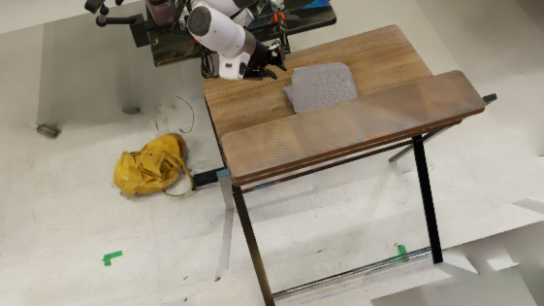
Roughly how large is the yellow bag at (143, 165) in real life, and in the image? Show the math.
Physical span ≈ 28.2 cm
Edge pixels: (115, 165), (185, 165)
Span in the image = 185 - 115 = 70 px
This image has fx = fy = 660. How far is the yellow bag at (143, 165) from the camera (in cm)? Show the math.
Distance = focal length * physical span / span in the image = 660 * 28.2 / 70 = 265.9 cm
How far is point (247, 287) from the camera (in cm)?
230.6
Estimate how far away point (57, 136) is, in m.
3.019
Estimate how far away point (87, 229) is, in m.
2.608
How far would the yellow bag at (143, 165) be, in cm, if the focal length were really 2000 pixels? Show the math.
Distance = focal length * physical span / span in the image = 2000 * 28.2 / 70 = 805.7 cm
